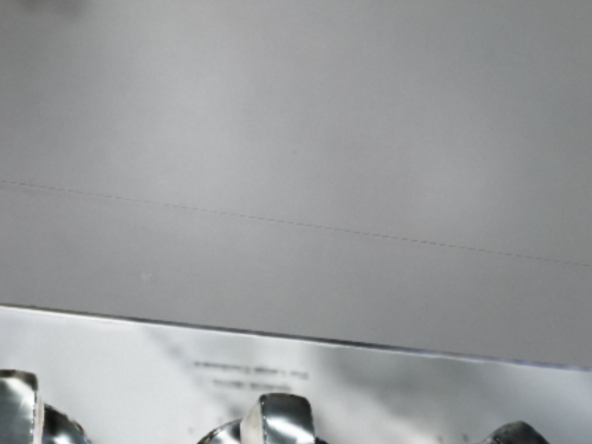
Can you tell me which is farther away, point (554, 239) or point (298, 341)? Of point (554, 239) and point (298, 341), the more remote from the camera is point (554, 239).
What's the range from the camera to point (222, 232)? Along the camera's viewing axis, point (222, 232) is 132 centimeters out.
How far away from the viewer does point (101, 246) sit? Along the camera's viewing axis, point (101, 246) is 126 centimeters out.
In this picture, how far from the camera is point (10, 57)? Looking through the camera, point (10, 57) is about 136 centimeters away.
